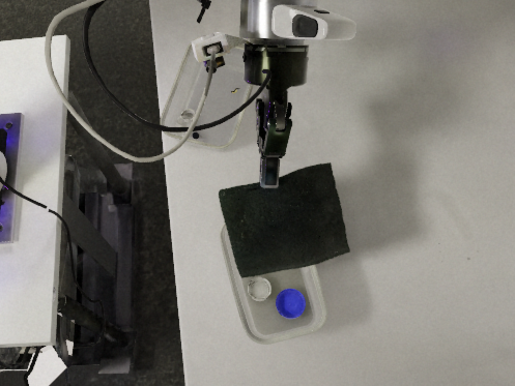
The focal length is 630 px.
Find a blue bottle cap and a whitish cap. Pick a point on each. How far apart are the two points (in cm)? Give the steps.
Blue bottle cap: pixel (289, 301), depth ≈ 85.6 cm
Whitish cap: pixel (257, 290), depth ≈ 86.7 cm
Offset across the image ≈ 4.4 cm
Depth offset = 86.7 - 85.6 = 1.1 cm
Distance = √(offset across the image² + depth offset²) = √(4.4² + 1.1²) = 4.5 cm
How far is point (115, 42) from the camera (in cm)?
211.7
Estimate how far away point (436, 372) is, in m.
0.804
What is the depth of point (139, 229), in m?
1.874
